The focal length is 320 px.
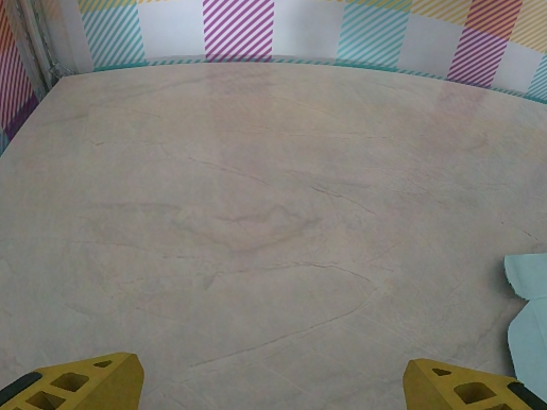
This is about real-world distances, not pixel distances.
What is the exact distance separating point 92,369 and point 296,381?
107 mm

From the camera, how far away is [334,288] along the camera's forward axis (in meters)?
0.184

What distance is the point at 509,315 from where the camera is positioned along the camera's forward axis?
0.167m

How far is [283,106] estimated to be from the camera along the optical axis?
299mm

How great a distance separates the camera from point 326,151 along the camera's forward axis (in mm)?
260

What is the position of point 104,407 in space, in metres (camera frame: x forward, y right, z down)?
(0.072, -0.051, 0.060)

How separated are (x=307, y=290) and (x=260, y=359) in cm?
5.0

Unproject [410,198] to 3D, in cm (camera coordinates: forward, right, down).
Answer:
(23.1, 10.7, -0.5)

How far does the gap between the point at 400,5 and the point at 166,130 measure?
321 mm

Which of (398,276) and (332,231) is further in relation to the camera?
(332,231)

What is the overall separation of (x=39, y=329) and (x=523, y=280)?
0.339 m

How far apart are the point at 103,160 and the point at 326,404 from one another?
24.9 cm

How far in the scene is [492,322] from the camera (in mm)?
165

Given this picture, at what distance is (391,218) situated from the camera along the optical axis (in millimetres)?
218

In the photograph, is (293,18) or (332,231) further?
(293,18)

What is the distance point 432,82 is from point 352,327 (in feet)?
1.125

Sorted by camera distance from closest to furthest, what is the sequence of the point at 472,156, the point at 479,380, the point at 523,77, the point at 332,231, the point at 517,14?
the point at 479,380 → the point at 332,231 → the point at 472,156 → the point at 517,14 → the point at 523,77

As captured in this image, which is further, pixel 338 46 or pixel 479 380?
pixel 338 46

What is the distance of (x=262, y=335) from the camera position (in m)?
0.165

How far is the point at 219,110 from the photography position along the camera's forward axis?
29.2cm

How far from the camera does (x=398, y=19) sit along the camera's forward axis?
337mm

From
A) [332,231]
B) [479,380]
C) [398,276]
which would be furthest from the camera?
[332,231]

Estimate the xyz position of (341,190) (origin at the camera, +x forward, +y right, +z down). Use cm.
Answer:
(23.3, 5.1, -1.1)
